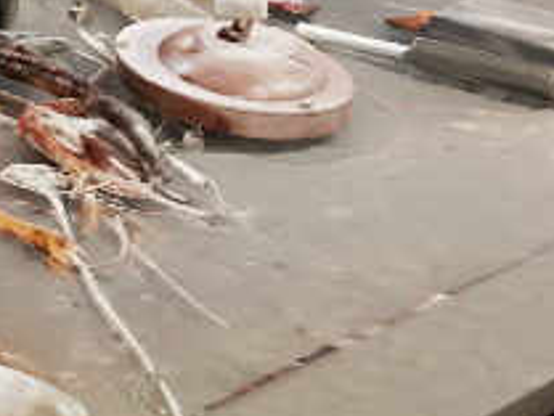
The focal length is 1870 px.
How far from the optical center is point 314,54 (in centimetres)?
152.9

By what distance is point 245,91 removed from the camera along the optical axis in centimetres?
145.5

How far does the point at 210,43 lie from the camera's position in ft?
4.91

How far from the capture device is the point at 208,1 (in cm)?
164.9

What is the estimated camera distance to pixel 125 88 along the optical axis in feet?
4.87

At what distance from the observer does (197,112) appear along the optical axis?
56.81 inches

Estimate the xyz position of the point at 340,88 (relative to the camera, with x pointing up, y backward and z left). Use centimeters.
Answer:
(9.7, -152.3, -5.1)

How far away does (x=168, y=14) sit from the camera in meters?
1.66

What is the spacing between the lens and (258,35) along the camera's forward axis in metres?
1.53

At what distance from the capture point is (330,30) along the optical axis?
170.0cm
